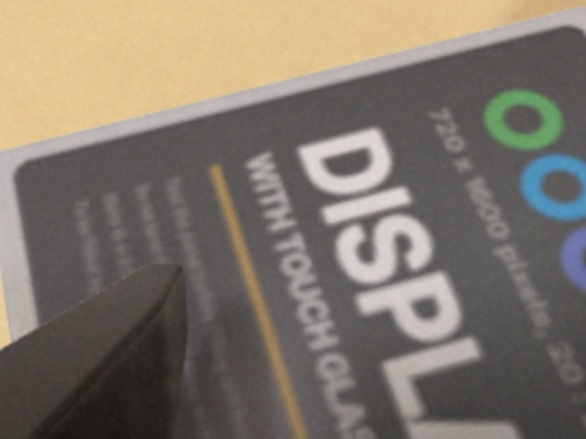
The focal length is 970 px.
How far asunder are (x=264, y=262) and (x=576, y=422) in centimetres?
4.4

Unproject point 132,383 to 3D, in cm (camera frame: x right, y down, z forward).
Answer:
(-1.4, 1.5, 8.6)

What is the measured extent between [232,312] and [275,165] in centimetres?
2.5

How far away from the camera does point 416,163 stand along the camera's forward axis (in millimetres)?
141

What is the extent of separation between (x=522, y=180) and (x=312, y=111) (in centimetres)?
3.2

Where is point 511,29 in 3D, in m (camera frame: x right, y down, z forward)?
(0.034, -0.030, 0.155)

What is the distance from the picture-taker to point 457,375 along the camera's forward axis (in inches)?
4.82

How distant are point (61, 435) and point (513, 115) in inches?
3.76

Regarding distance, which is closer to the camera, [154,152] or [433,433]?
[433,433]

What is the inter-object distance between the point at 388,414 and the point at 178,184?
0.147 ft

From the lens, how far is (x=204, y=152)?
14.2 cm

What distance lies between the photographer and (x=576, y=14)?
15.7 centimetres

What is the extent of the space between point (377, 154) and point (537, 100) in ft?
0.09

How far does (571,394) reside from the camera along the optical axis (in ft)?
0.40

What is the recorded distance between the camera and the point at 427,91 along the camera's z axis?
0.15 metres

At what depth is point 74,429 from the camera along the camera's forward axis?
0.237ft

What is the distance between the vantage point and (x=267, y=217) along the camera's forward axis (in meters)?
0.14

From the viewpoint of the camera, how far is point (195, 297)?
12.9 centimetres

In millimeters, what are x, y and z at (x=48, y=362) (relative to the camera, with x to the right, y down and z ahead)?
(-20, 12, 78)
